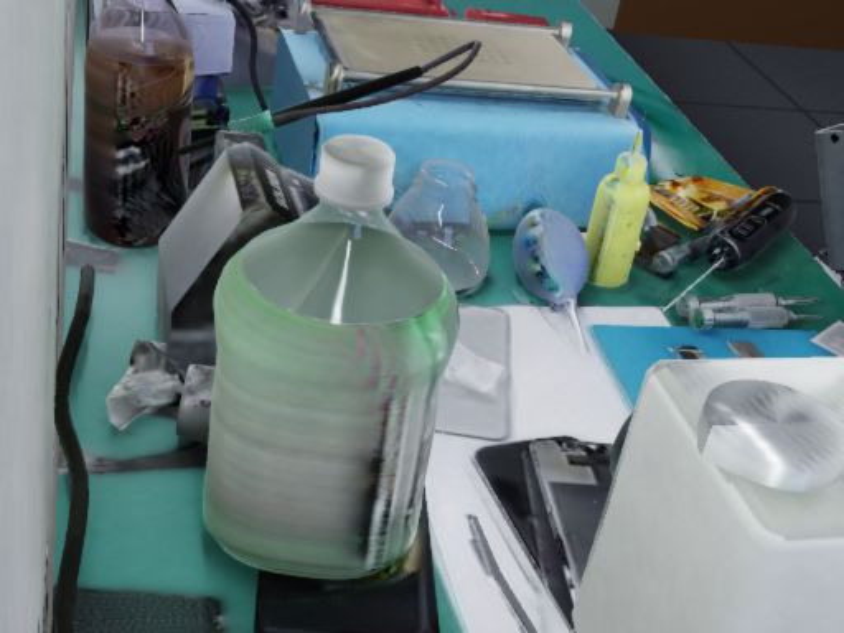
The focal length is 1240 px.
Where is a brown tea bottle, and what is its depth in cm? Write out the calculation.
Position in the image: (150, 167)
Edges: (84, 123), (190, 125)
Span in the image = √((190 − 84)² + (125 − 123)²) = 106 px
Real span ≈ 6.5 cm
Distance from the camera = focal length × real span ÷ span in the image = 1240 × 6.5 ÷ 106 = 76.0 cm
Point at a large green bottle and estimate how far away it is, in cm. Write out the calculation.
Position in the image: (309, 295)
Edges: (214, 383), (439, 396)
Span in the image = √((439 − 214)² + (396 − 383)²) = 225 px
Real span ≈ 9.6 cm
Distance from the camera = focal length × real span ÷ span in the image = 1240 × 9.6 ÷ 225 = 52.9 cm
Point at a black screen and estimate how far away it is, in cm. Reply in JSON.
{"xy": [525, 511], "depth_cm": 64.3}
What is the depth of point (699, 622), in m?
0.258
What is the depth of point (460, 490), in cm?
65.6
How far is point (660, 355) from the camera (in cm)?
79.5
